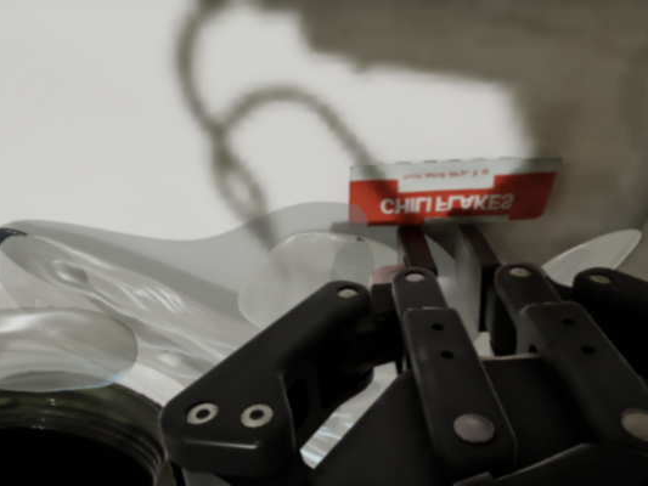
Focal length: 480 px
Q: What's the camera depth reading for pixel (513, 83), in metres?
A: About 0.133 m.
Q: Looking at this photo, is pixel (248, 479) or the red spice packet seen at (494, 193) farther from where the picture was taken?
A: The red spice packet seen at (494, 193).
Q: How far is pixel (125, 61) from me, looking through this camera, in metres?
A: About 0.133 m.
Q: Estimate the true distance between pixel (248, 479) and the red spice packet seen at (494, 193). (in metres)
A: About 0.113 m.
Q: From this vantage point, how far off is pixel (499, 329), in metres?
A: About 0.128 m.
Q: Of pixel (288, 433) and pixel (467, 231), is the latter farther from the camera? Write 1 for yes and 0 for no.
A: 1
